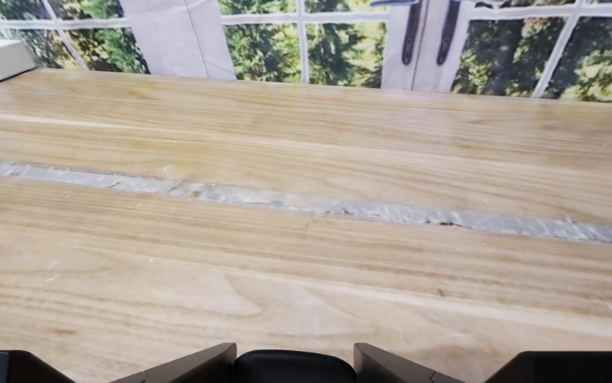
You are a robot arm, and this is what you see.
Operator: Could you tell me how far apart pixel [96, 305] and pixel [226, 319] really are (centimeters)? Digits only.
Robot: 8.8
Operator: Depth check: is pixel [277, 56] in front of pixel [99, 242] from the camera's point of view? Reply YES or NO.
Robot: NO.
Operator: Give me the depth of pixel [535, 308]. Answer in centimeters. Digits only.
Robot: 18.9
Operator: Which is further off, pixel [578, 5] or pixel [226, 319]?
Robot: pixel [578, 5]
